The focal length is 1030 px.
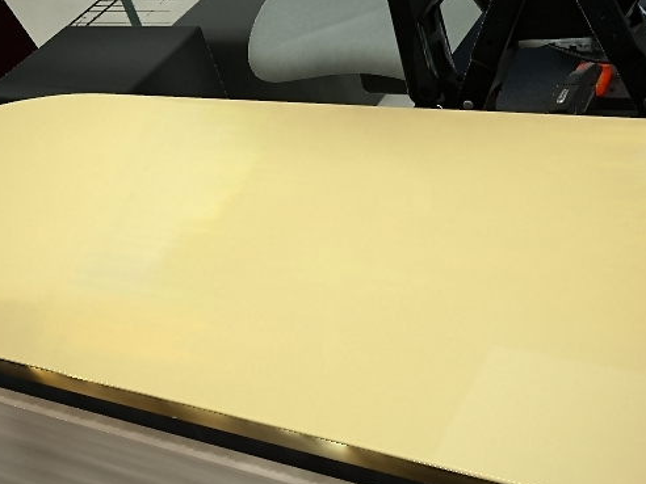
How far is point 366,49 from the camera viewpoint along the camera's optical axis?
4.978 feet

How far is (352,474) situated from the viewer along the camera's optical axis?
0.307m

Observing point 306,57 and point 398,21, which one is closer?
point 398,21

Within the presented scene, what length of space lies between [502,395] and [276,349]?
71 millimetres

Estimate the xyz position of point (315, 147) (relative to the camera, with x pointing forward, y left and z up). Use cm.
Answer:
(38.4, 0.3, 3.5)

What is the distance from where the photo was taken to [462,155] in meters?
0.353

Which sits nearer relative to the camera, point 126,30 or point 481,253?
point 481,253

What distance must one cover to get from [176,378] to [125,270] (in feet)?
0.213

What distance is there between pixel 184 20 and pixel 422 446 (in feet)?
6.910

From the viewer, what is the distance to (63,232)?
15.19 inches

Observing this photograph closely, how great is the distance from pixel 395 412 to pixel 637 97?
0.637 ft

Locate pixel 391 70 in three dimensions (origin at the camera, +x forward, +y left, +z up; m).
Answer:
(1.500, -0.100, 0.250)

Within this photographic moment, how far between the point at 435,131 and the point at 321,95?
181.1 centimetres

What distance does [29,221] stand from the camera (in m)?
0.400

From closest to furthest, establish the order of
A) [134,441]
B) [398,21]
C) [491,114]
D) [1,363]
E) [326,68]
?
[134,441] → [1,363] → [491,114] → [398,21] → [326,68]

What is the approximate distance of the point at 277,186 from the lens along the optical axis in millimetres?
370

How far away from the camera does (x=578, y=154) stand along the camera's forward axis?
1.102ft

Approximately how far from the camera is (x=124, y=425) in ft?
1.023

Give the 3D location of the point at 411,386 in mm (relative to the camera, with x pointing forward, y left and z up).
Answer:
(275, -24, -39)

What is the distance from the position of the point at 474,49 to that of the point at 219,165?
0.115 metres

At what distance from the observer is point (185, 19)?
7.450 ft

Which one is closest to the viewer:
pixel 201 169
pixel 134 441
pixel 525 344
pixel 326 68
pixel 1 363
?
pixel 525 344
